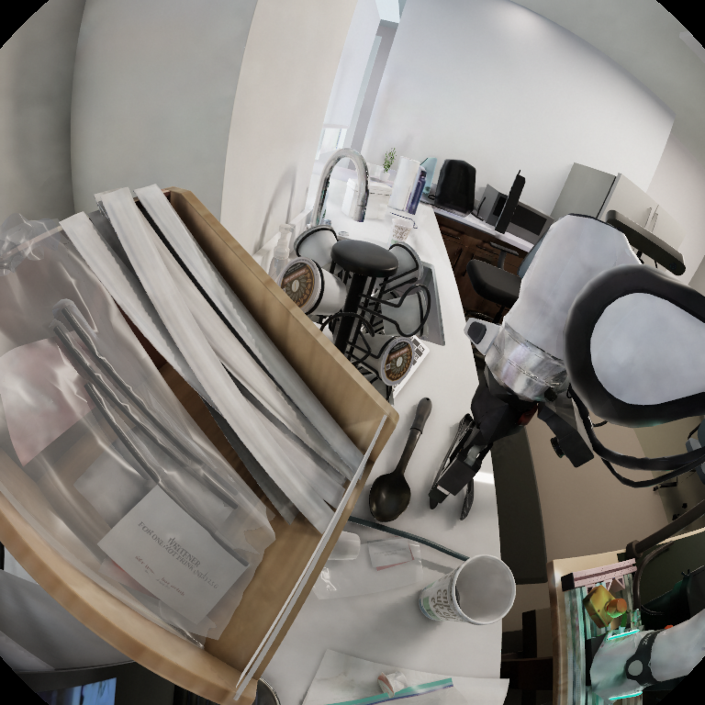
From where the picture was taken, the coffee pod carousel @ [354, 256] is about 277 mm away.
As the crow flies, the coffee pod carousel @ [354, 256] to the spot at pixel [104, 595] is 288 mm.
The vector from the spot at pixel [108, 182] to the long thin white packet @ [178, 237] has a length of 588 mm.
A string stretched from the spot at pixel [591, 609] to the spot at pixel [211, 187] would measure 1104 mm.
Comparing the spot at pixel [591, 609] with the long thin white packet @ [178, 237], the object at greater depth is the spot at pixel [591, 609].
